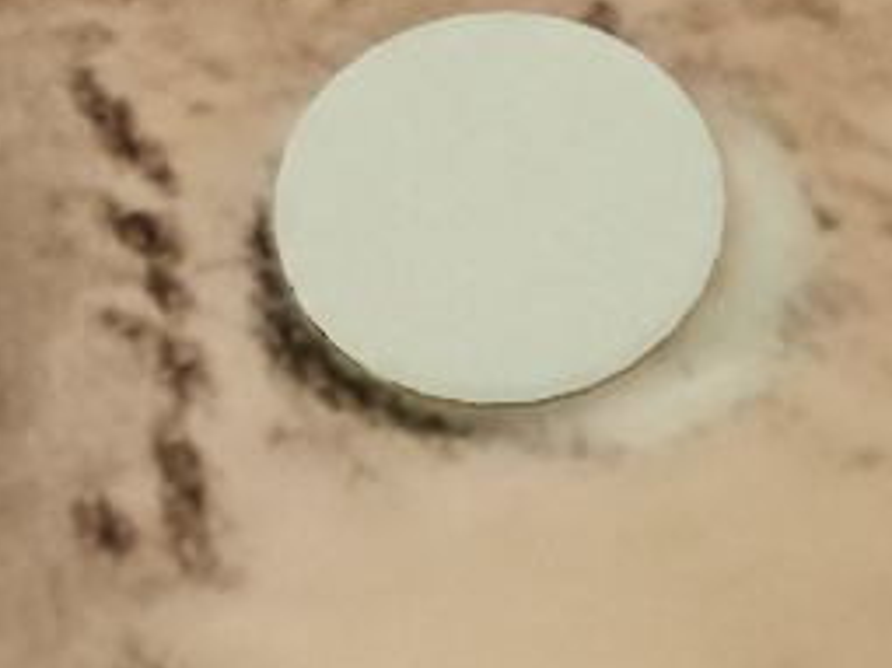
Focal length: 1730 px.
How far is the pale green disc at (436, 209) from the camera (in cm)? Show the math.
Actual size ≈ 3.4 cm
Edge pixels: (277, 209), (724, 209)
Size in the image = 724 − 277 = 447 px
Depth = focal length × actual size / size in the image = 1730 × 3.4 / 447 = 13.2 cm
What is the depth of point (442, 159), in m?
0.138
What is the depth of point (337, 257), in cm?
13.6
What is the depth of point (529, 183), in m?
0.136
